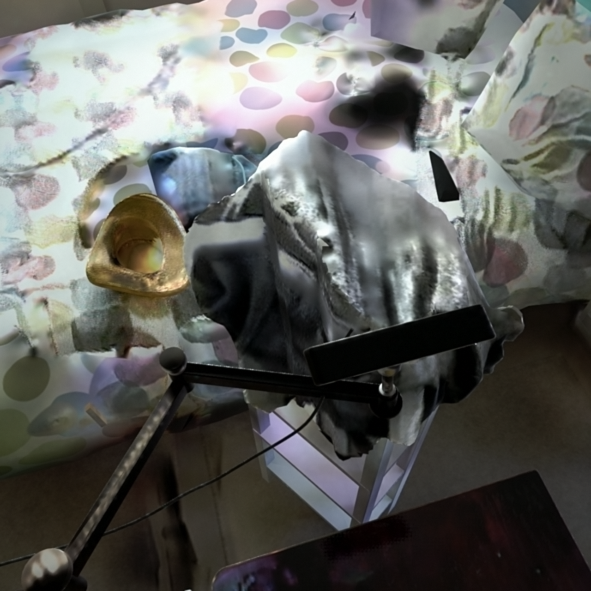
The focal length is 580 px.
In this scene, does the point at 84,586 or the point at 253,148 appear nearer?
the point at 84,586

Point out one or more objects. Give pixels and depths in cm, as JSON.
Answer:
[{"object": "hat", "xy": [146, 248], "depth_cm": 158.1}]

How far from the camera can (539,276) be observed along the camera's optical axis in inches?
62.01

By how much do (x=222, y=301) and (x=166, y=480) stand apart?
3.318ft

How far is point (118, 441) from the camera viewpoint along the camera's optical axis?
158.9 centimetres

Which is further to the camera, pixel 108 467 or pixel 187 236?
pixel 108 467

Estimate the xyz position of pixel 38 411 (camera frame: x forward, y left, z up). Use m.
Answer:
(1.388, 0.619, -0.278)

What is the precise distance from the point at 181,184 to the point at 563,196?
3.506ft

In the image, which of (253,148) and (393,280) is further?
(253,148)

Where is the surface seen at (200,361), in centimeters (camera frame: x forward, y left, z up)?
(142.5, 23.6, -16.3)

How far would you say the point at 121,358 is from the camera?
1.411m

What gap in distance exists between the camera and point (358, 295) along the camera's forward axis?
2.184 feet

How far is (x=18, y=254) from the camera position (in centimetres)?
162.3

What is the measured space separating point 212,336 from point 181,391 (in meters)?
0.799

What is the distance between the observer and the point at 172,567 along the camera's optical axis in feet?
4.903

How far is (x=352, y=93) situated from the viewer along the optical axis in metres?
1.931

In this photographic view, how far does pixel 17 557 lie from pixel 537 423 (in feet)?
4.843

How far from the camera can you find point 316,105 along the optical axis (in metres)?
1.910
